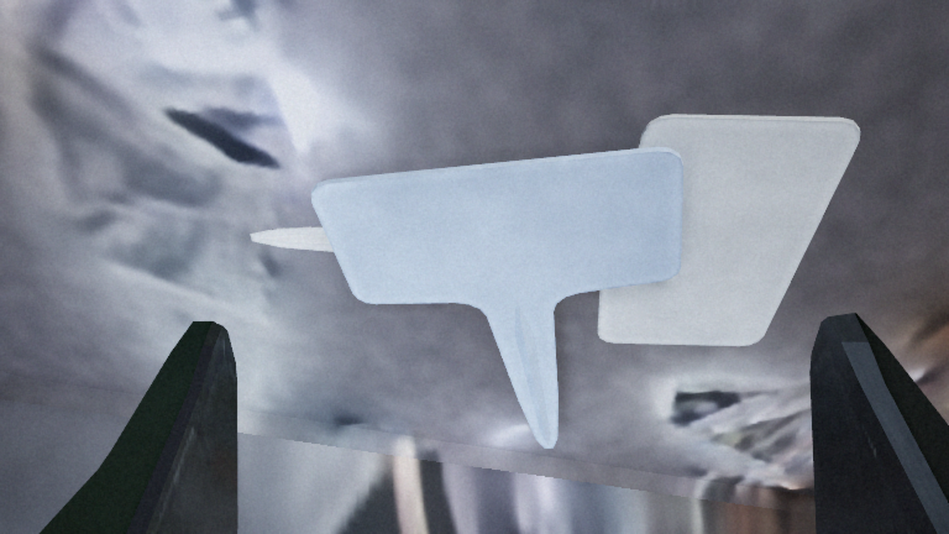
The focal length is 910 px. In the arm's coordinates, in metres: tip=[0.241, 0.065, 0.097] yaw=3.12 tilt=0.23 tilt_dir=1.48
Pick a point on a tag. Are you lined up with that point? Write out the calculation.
Tag: pixel (560, 234)
Where the gripper would land: (523, 230)
Gap right in the picture ~ 0.006 m
Gap up in the picture ~ -0.001 m
Picture right, in the arm's axes = (cos(yaw), sin(yaw)) = (cos(3.12), sin(3.12)) = (-1.000, 0.022)
Picture up, in the arm's axes = (-sin(yaw), cos(yaw)) = (-0.022, -1.000)
Move = gap right * picture right + gap up * picture up = 0.006 * (-1.000, 0.022) + (-0.001) * (-0.022, -1.000) = (-0.006, 0.001) m
Target = tip + move = (0.241, 0.065) + (-0.006, 0.001) = (0.235, 0.066) m
Length of the move = sqrt((-0.006)**2 + 0.001**2) = 0.006 m
Lined up (within 0.02 m)? 0.006 < 0.02, so yes
